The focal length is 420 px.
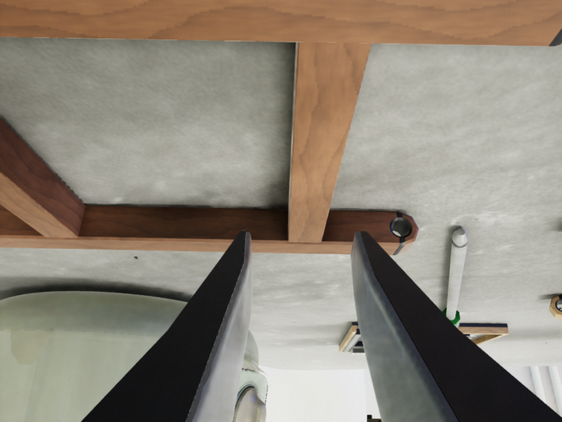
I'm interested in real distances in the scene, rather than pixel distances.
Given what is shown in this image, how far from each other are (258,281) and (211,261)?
5.1 centimetres

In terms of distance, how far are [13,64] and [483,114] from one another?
0.129 metres

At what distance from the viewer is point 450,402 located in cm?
6.1

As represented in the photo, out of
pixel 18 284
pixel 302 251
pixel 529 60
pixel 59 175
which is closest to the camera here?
pixel 529 60

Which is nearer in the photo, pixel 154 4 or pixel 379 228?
pixel 154 4

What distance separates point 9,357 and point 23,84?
225 millimetres

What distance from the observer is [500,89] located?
0.113 metres

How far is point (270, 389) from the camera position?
3.043 feet

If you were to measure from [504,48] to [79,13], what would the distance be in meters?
0.093

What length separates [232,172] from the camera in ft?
0.513

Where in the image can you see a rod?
[463, 237]

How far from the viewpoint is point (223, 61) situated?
10.6 centimetres

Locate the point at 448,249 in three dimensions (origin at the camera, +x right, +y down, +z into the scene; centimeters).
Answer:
(9.0, 2.1, 22.7)

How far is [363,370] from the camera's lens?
1.562 meters

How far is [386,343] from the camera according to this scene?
0.271 ft

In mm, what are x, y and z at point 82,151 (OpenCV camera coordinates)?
(-69, -21, 145)

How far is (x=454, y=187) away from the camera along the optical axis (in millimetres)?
163

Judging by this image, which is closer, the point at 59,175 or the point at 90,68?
the point at 90,68
